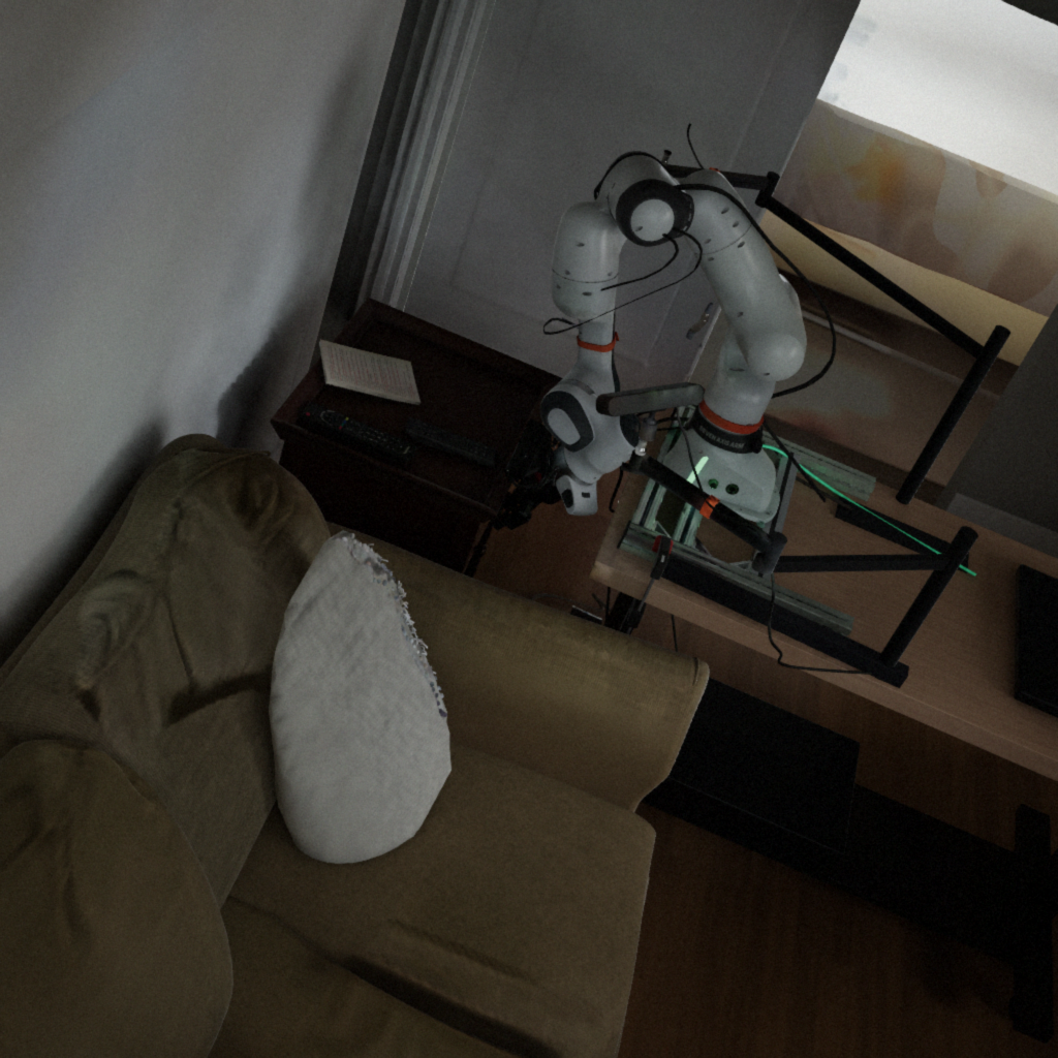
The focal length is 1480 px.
**Question:** what length is the pillow at x=358, y=765
1) 0.5 meters 2) 0.2 meters 3) 1.0 meters
**Answer:** 1

**Question:** What's the distance between the black remote at x=380, y=442 and the pillow at x=358, y=765?
1) 0.4 meters 2) 0.7 meters
**Answer:** 2

**Question:** Which object, the black remote at x=380, y=442 or the pillow at x=358, y=765, has more distance to the camera?
1) the black remote 2) the pillow
**Answer:** 1

**Question:** What's the camera's distance to the book at x=380, y=372?
1) 4.3 meters 2) 2.8 meters
**Answer:** 2

